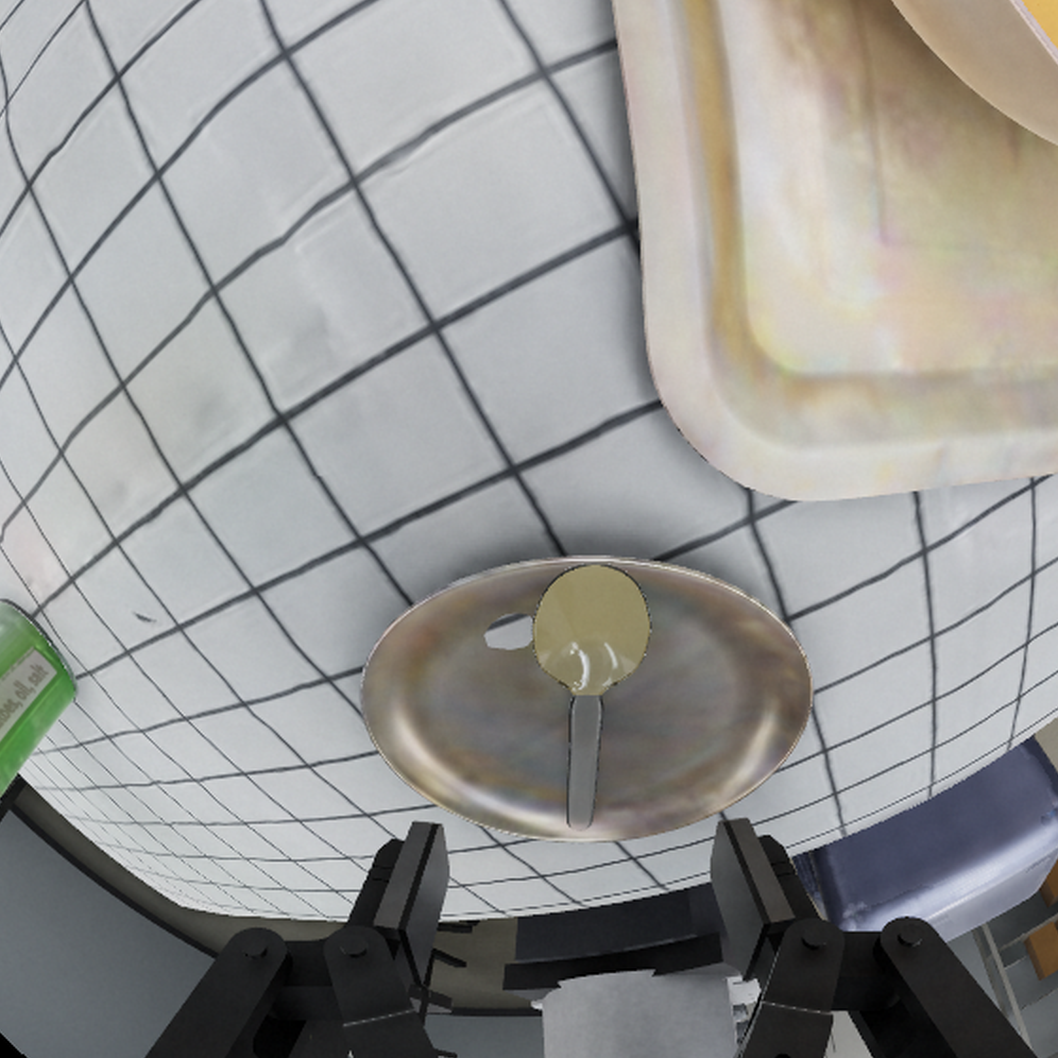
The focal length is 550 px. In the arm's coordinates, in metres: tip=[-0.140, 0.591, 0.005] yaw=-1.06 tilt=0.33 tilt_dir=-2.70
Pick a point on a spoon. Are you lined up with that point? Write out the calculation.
Spoon: pixel (586, 650)
Spot straight below the gripper: (581, 722)
Gap right in the image ≈ 0.001 m
Gap up in the image ≈ 0.025 m
Image right, in the arm's axes = (cos(yaw), sin(yaw)) = (cos(-1.06), sin(-1.06)) = (0.489, -0.872)
Image up, in the arm's axes = (-sin(yaw), cos(yaw)) = (0.872, 0.489)
Move = gap right × image right + gap up × image up = 0.001 × (0.489, -0.872) + 0.025 × (0.872, 0.489) = (0.022, 0.011) m
New position = tip + move = (-0.140, 0.591) + (0.022, 0.011) = (-0.118, 0.602) m
Length of the move = √(0.022² + 0.011²) = 0.025 m
Lined up (within 0.02 m)? 0.025 ≥ 0.02, so no
